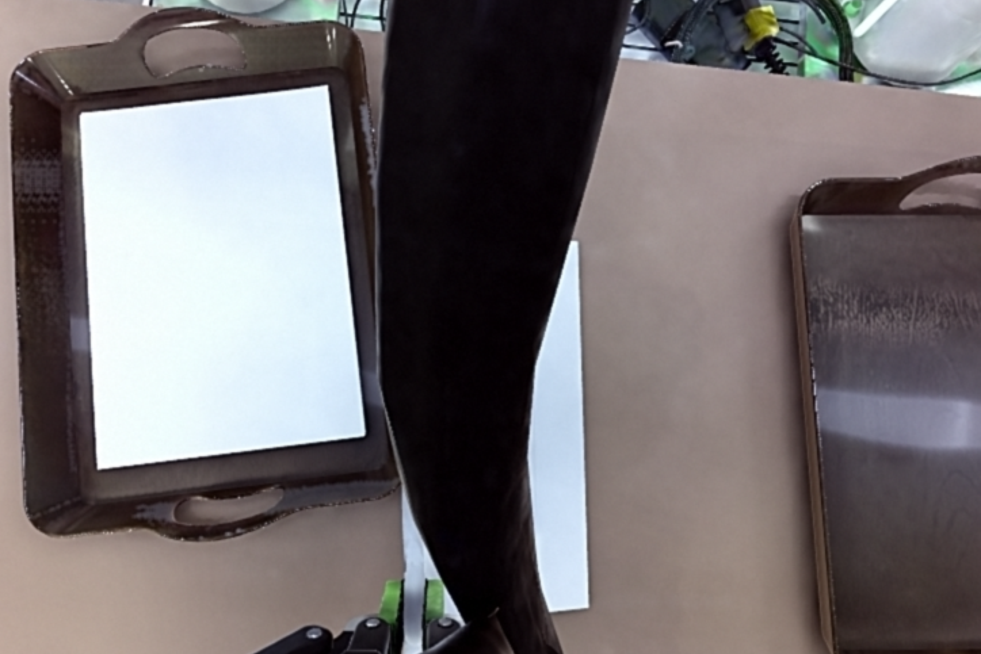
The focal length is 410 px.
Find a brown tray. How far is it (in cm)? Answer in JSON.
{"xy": [46, 382], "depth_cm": 32.2}
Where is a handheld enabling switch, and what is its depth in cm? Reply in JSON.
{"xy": [743, 44], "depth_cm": 48.7}
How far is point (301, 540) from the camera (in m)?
0.330
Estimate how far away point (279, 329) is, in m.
0.332
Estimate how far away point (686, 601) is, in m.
0.327
